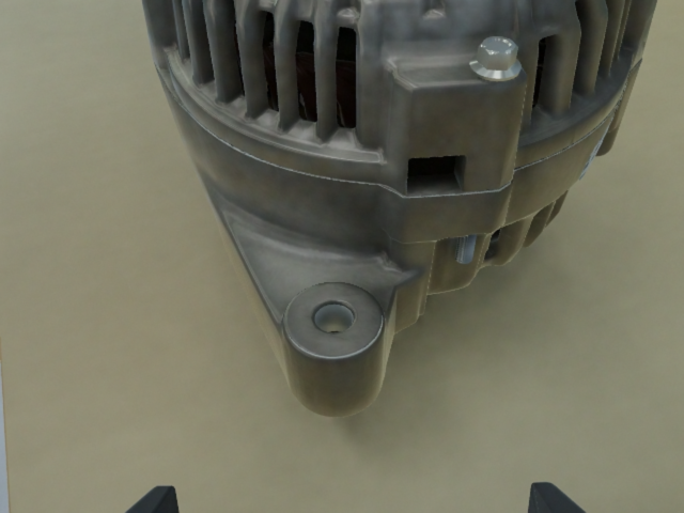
**Need to know if the through bolt at column 496, row 57 is further from the camera than point column 243, row 141. Reply YES or NO.**
NO.

**Camera-wise, point column 307, row 233 or point column 215, row 352, which is closer?**
I'd say point column 307, row 233.

**Work out how far the grey alternator at column 348, row 236 is from the camera's viewpoint. In inches, please.**
Estimated at 7 inches.

